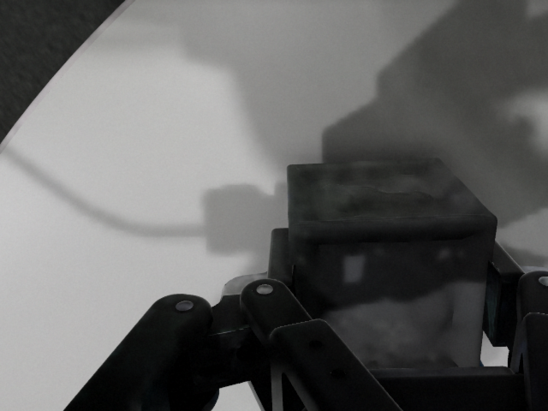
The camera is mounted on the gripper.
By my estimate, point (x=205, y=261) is 22 cm from the camera.
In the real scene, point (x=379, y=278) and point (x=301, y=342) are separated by 5 cm, point to point.
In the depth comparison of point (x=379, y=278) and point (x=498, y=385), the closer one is point (x=498, y=385).
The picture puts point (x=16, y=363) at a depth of 24 cm.
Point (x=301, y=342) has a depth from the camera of 10 cm.
